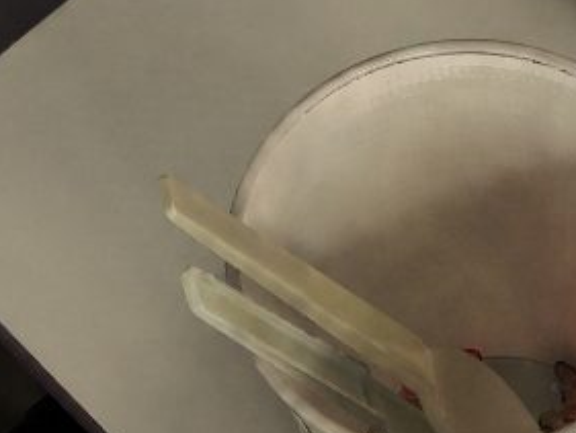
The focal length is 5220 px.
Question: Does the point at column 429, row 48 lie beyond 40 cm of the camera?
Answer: Yes

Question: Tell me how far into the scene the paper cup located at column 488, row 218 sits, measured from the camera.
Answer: 103.2 cm

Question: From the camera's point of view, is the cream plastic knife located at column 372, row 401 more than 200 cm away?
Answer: No

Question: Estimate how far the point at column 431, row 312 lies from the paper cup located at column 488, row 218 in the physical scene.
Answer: 3.3 cm

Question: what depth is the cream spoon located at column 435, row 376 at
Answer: 103.0 cm

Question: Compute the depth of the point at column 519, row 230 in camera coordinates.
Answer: 103.4 cm

